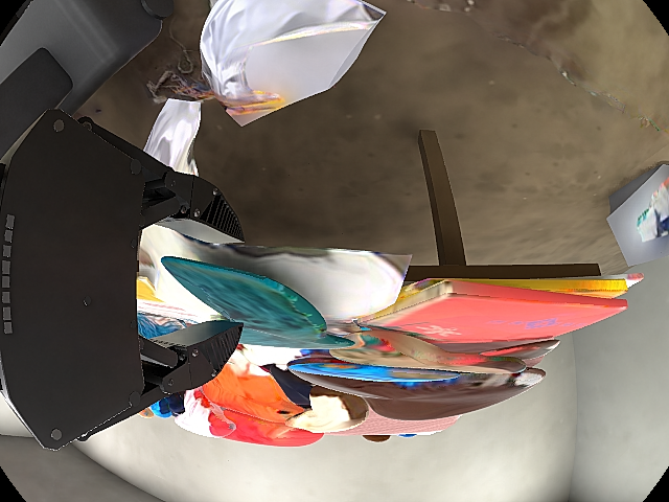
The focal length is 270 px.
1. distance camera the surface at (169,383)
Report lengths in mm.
Depth: 91 millimeters.
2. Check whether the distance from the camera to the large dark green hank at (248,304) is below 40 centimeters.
yes
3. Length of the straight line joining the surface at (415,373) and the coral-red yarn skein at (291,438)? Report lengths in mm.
I get 338 millimeters.
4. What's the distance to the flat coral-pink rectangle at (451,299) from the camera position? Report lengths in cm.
Roughly 18.1 centimeters from the viewpoint.
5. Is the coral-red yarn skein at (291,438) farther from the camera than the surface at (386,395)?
yes
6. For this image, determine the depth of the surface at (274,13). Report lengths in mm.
The depth is 327 millimeters.
